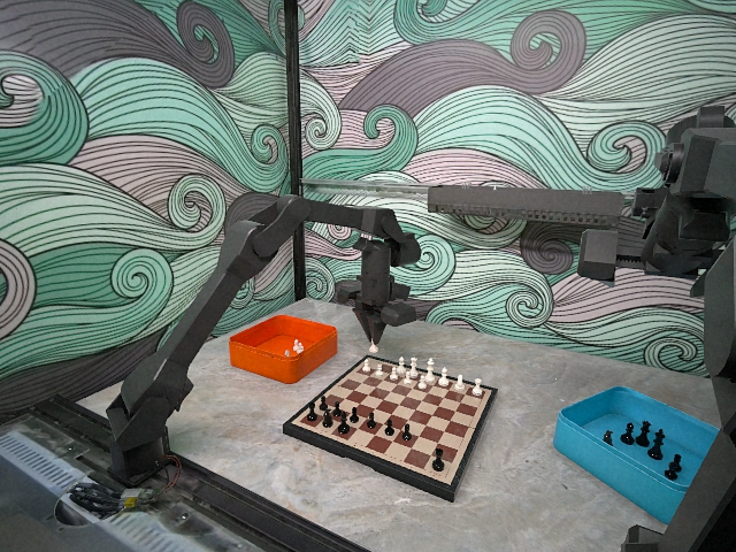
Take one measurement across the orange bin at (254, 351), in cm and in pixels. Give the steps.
True size ≈ 22.1 cm
Edge pixels: (231, 336), (328, 359)
Apparent size = √((328 - 231)² + (359 - 336)²) = 100 px
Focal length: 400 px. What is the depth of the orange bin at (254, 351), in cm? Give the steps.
Depth = focal length × true size / apparent size = 400 × 22.1 / 100 = 88.4 cm
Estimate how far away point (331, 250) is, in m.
1.29
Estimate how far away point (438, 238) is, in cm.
111.9
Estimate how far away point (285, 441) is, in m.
0.63
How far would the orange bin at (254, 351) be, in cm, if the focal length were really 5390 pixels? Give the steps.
Depth = focal length × true size / apparent size = 5390 × 22.1 / 100 = 1191.2 cm
